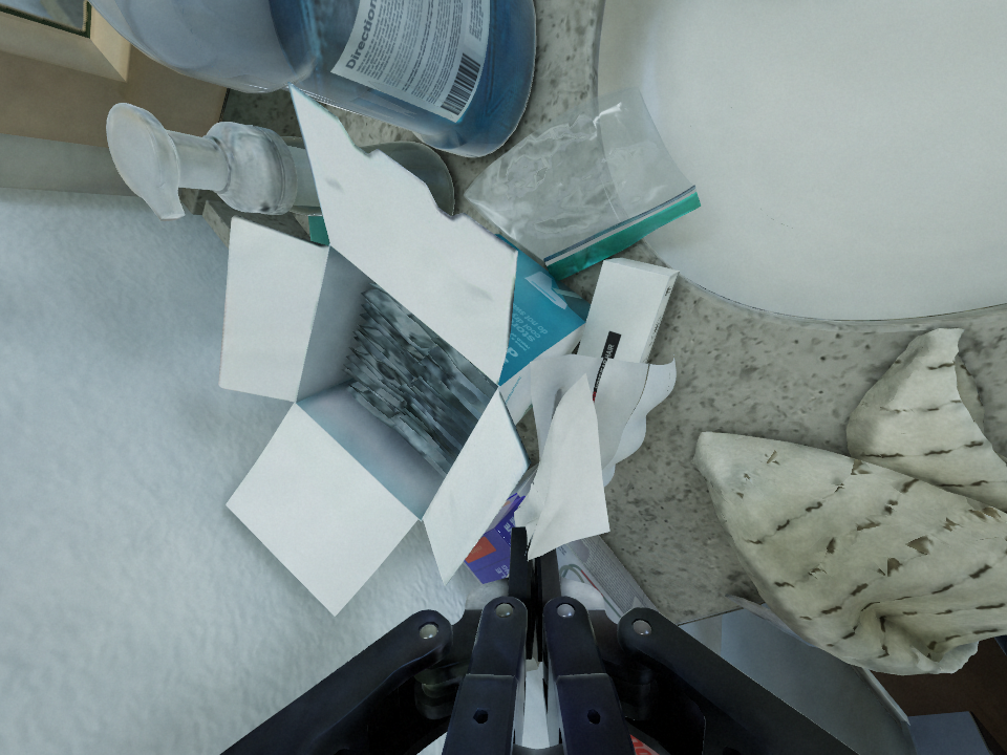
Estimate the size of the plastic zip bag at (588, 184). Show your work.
Actual size ≈ 12.0 cm
Edge pixels: (503, 233), (662, 142)
Size in pixels = √((662 − 503)² + (233 − 142)²) = 183 px
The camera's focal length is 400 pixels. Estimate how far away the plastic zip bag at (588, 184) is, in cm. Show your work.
Depth = focal length × actual size / size in pixels = 400 × 12.0 / 183 = 26.2 cm
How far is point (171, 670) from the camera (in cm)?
19.7
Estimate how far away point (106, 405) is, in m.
0.238
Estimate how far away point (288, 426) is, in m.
0.233
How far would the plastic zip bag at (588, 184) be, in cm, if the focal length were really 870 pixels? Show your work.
Depth = focal length × actual size / size in pixels = 870 × 12.0 / 183 = 57.0 cm
